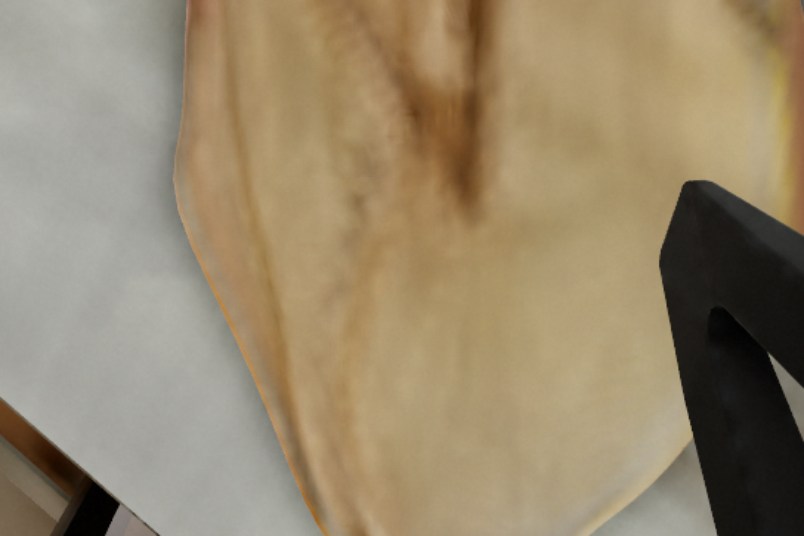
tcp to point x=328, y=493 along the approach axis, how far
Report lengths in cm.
1.3cm
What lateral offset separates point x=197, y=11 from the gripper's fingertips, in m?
left by 0.025m
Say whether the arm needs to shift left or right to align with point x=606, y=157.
right
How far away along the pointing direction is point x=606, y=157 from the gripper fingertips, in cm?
3.6cm
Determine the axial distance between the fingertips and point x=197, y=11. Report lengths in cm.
6.2cm
